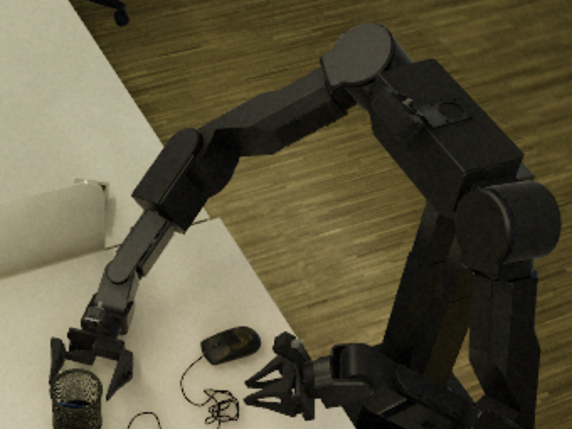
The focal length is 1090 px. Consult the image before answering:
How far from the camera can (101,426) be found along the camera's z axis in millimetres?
1847

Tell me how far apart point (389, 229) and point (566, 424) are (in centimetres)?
81.7

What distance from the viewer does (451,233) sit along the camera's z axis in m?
2.08

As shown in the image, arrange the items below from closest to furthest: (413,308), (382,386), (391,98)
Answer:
(382,386)
(391,98)
(413,308)

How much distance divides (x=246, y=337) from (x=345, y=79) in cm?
49.3

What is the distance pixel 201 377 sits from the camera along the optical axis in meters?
1.95

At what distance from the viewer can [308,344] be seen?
3099 mm

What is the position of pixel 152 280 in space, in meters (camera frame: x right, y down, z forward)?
(-0.258, 0.126, 2.098)

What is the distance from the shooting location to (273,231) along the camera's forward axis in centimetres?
340.2

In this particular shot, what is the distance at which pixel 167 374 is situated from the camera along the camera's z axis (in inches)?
76.48

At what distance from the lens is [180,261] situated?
7.024 ft

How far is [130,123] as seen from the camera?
2475 mm

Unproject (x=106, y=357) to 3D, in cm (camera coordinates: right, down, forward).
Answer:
(-31.6, 25.3, 190.8)

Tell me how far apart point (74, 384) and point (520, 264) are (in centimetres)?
75.9

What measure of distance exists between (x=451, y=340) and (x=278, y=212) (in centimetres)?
137.2

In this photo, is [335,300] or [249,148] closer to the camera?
[249,148]

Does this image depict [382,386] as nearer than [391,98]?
Yes

